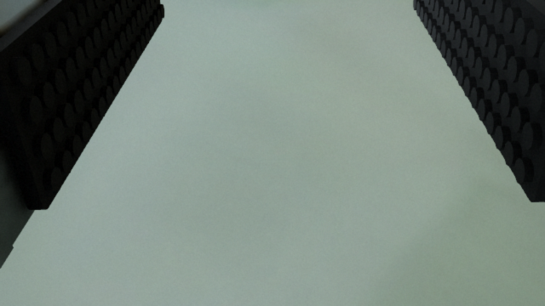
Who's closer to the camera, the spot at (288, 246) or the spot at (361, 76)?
The spot at (288, 246)
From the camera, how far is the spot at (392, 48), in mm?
212 millimetres
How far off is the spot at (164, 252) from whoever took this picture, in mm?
118 millimetres
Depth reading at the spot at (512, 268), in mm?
137 millimetres
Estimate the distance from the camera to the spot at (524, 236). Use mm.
146 millimetres
